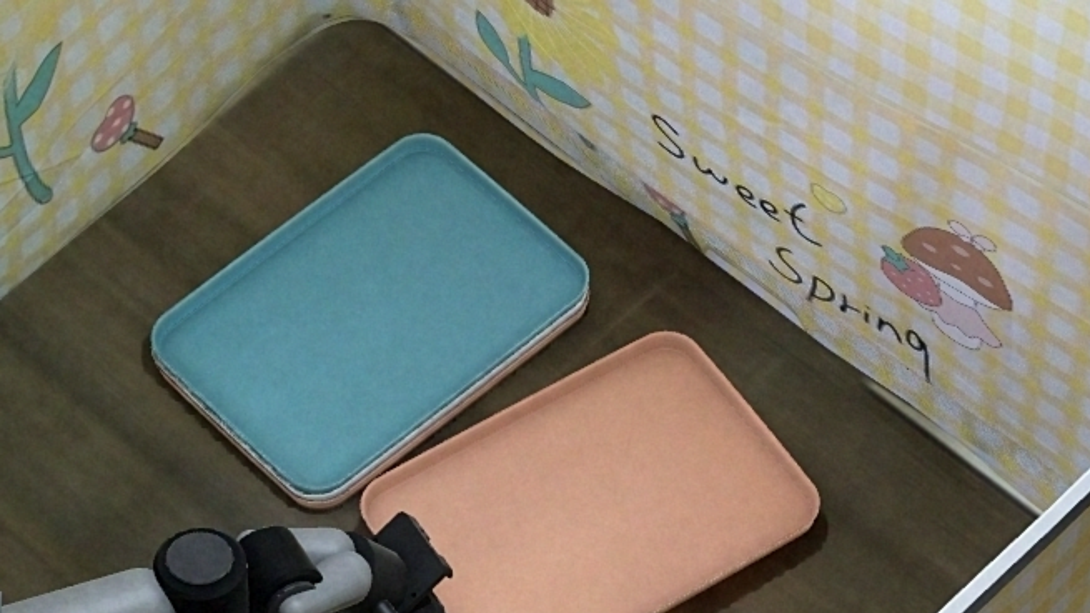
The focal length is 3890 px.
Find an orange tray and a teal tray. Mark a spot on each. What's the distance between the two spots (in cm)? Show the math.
Orange tray: pixel (624, 452), depth ≈ 299.7 cm
Teal tray: pixel (396, 270), depth ≈ 310.4 cm
Gap in the image plane ≈ 23.3 cm
Depth gap = 310.4 − 299.7 = 10.7 cm
Total distance = √(gap in the image plane² + depth gap²) = √(23.3² + 10.7²) = 25.6 cm
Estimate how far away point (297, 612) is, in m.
2.707
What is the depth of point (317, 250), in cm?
311.6
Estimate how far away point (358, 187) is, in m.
3.147
